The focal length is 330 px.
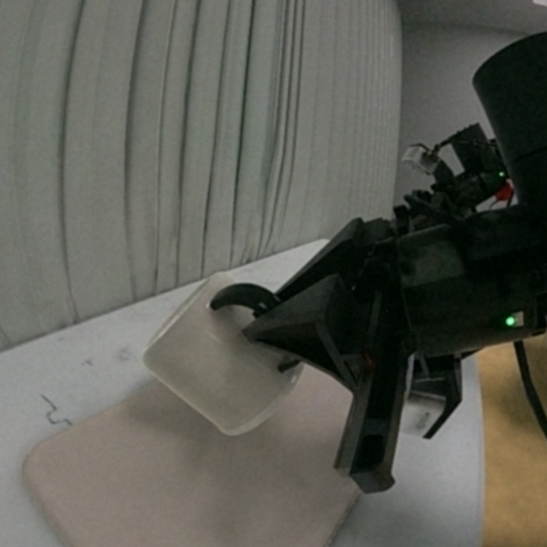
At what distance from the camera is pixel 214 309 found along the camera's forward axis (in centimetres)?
19.1

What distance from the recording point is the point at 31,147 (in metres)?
0.30

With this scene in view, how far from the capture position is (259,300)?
175mm

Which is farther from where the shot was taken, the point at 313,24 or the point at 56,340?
the point at 313,24

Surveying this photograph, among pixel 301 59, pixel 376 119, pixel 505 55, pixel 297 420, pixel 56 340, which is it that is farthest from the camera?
pixel 376 119

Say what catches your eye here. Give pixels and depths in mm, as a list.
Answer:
- cream mug [218,311]: 194 mm

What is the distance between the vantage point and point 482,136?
1.282 ft

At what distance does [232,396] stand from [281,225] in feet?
2.58

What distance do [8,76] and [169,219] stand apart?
0.36 metres

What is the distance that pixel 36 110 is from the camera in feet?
0.96

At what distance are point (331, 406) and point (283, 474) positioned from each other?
0.10 meters

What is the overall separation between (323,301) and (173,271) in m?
0.51

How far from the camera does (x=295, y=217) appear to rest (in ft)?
3.33

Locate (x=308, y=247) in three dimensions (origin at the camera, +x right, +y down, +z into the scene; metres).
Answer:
(0.114, -0.085, 1.068)

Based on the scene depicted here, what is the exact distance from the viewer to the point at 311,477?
0.20 m

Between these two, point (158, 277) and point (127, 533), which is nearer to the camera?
point (127, 533)

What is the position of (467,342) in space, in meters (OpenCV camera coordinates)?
(0.077, 0.027, 0.112)

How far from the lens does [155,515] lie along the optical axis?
0.508ft
